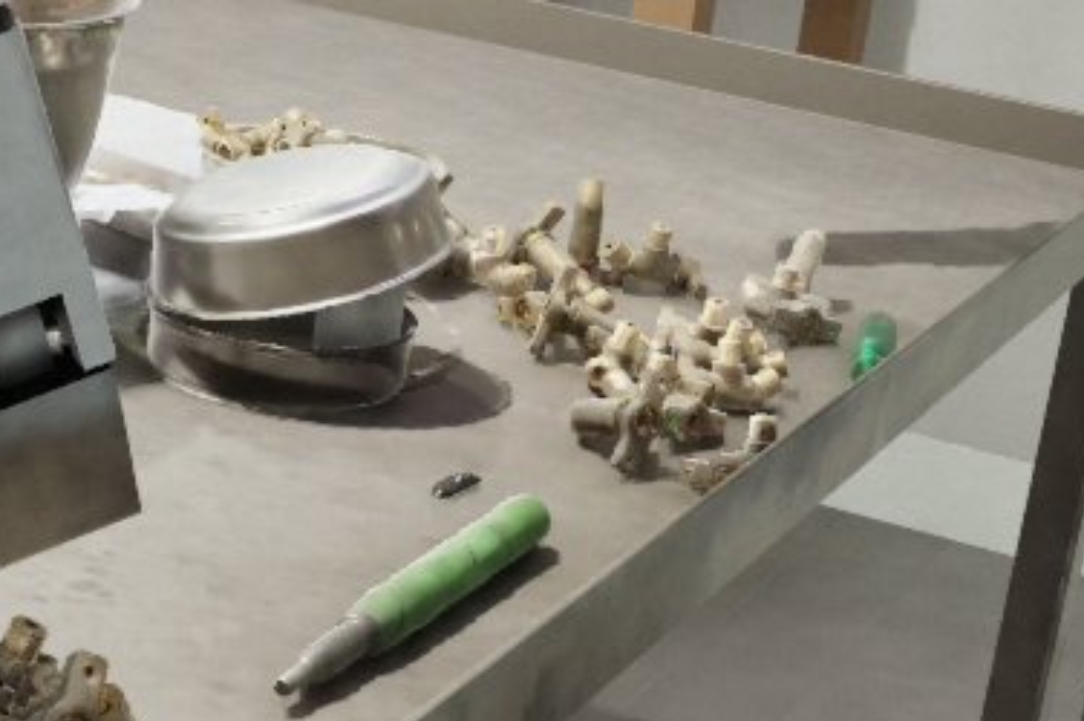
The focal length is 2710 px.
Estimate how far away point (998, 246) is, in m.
1.280
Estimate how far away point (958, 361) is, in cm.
105.3
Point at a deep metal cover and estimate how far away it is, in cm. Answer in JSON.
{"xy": [338, 217], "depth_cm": 88.9}
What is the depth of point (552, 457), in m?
0.898
